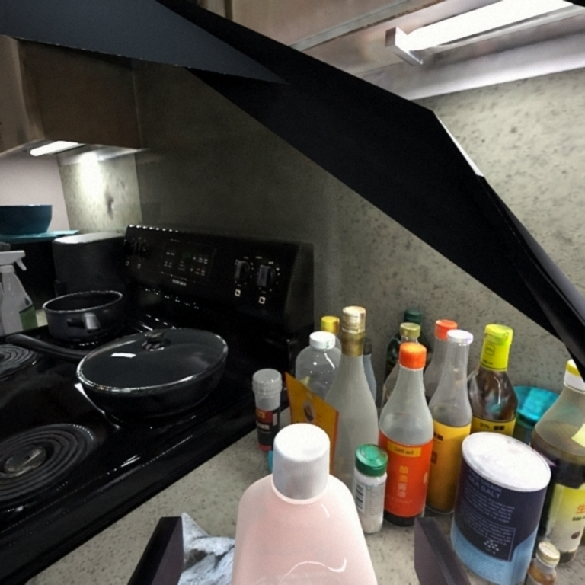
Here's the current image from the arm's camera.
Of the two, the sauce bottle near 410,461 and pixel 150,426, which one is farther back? Pixel 150,426, it's more distant.
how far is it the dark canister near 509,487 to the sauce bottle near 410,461 That's roughly 10.5 cm.
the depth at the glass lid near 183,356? The glass lid near 183,356 sits about 63.2 cm away.
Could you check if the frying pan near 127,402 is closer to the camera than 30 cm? no
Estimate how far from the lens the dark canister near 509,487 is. Somewhere near 35.7 cm.
